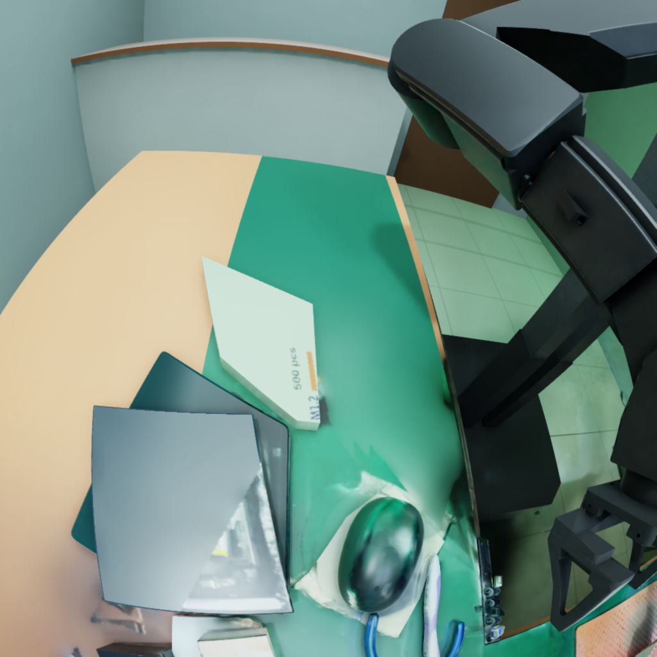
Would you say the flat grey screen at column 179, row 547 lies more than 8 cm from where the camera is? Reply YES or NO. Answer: YES.
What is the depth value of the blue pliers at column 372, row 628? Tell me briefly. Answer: That's 18.9 cm.
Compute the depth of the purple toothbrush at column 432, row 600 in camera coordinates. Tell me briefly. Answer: 20.7 cm from the camera.
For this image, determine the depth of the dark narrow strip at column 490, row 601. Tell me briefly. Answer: The dark narrow strip at column 490, row 601 sits about 21.2 cm away.
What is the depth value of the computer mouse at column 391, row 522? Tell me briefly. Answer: I'd say 23.0 cm.
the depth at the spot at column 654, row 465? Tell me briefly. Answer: It's about 11.8 cm away.
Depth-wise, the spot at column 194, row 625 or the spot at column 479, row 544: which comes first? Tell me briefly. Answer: The spot at column 194, row 625 is in front.
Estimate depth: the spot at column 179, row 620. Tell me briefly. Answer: Estimated at 17.3 cm.
